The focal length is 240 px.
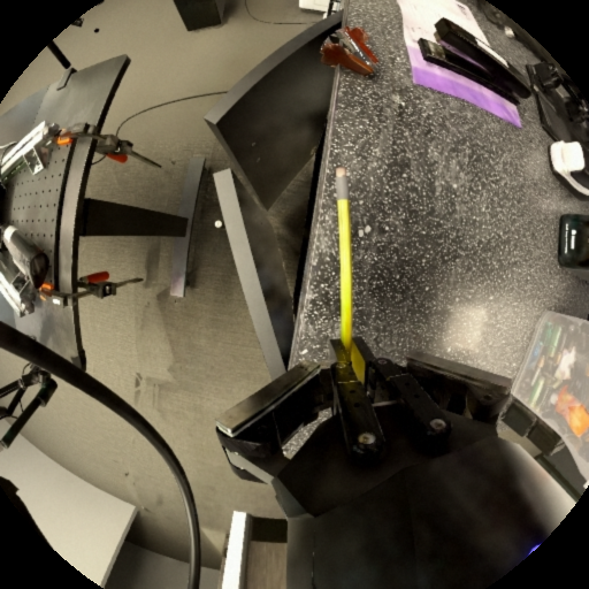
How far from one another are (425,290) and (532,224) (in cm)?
20.1

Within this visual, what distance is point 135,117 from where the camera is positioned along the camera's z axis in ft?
2.822

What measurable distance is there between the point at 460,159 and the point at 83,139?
0.528m

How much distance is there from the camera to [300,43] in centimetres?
18.0

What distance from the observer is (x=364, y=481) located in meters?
0.053

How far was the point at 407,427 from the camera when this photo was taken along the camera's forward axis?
7.3cm

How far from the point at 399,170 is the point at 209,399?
1338mm

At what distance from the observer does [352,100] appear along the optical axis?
168mm

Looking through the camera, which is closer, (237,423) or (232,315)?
(237,423)

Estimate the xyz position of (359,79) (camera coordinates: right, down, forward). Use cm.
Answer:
(6.3, -20.7, 16.2)

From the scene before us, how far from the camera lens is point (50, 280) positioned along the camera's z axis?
25.9 cm

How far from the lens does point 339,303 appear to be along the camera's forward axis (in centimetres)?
20.5

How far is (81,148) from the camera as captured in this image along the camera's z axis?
0.754 ft

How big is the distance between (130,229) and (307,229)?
0.622 meters

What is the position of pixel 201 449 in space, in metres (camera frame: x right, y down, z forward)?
(-0.602, 1.005, 1.269)

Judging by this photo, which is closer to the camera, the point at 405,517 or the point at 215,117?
the point at 405,517

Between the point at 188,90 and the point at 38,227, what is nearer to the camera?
the point at 38,227
